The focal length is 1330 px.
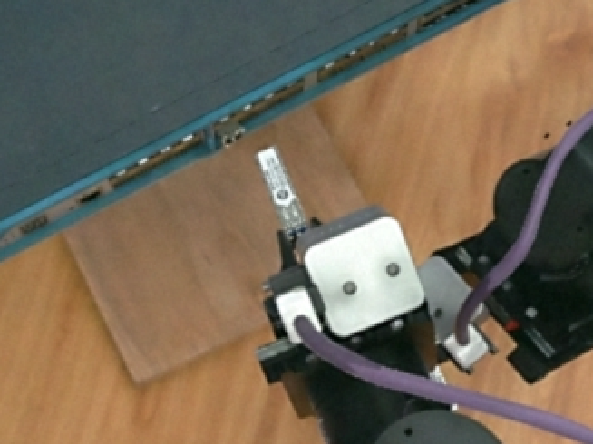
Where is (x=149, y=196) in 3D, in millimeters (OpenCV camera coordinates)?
(-116, -20, 1051)

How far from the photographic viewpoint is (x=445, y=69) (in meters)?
1.103

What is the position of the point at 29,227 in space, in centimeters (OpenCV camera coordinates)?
(-15.2, 0.3, 75.3)

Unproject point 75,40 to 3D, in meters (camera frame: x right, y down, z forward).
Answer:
(-0.127, -0.104, 0.761)

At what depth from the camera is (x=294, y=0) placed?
0.766 meters

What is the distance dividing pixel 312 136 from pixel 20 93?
0.359 meters

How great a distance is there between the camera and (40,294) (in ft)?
3.403

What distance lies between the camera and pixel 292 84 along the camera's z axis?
767 millimetres

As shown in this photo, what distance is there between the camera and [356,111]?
3.579 feet

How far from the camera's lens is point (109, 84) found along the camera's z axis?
752 millimetres

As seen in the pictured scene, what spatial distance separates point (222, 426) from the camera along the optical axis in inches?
39.22

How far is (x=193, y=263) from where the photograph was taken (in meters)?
1.029

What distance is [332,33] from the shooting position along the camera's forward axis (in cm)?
75.9
